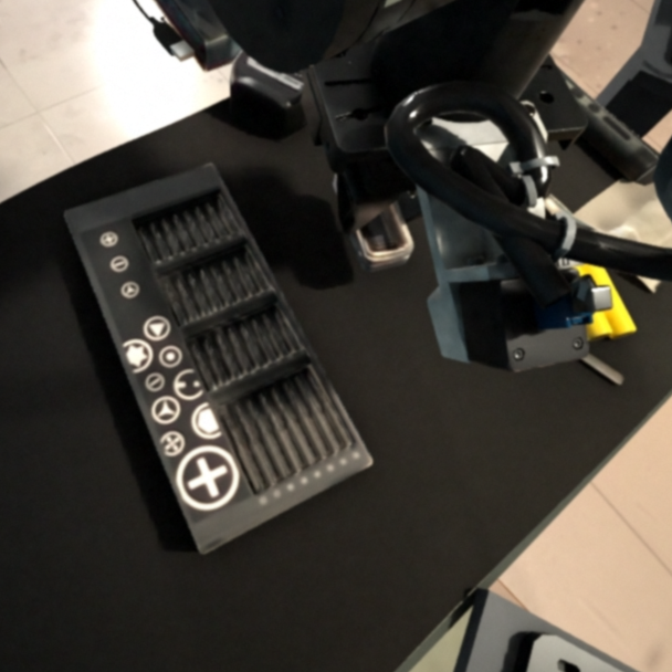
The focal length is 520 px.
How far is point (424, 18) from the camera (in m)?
0.160
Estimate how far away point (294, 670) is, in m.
0.237
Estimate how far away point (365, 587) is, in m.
0.253
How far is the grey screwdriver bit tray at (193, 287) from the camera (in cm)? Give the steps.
Real size ~ 19.3 cm
Opposite edges: (128, 190), (287, 509)
Size in the image = sqrt((287 - 128)**2 + (509 - 190)**2) = 356 px
Distance from the camera = focal length * real size / size in the image = 520 * 19.3 / 356 = 28.2 cm
